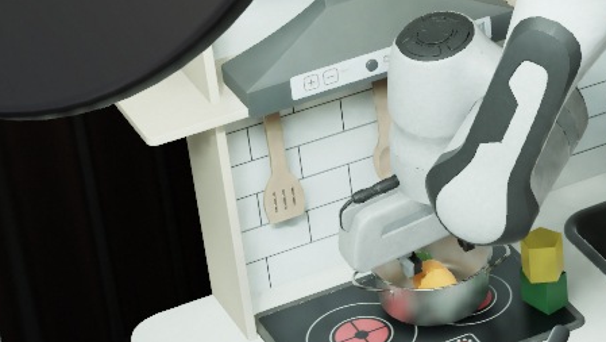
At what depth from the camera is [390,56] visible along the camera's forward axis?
6.889ft

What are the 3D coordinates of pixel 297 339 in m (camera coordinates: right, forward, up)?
(-0.005, 2.305, -0.162)

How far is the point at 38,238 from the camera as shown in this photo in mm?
3173

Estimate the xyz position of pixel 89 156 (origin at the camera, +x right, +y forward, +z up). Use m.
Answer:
(-0.278, 3.148, 0.020)

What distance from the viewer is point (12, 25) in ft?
3.92

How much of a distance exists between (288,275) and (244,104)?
10.98 inches

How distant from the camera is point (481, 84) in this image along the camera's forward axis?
6.811ft

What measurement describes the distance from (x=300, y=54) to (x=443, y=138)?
0.522ft

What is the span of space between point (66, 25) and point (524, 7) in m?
0.79

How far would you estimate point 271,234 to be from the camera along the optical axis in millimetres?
2364

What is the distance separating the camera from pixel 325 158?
2.35 metres

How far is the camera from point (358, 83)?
2.20 metres

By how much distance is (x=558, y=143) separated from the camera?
6.754ft
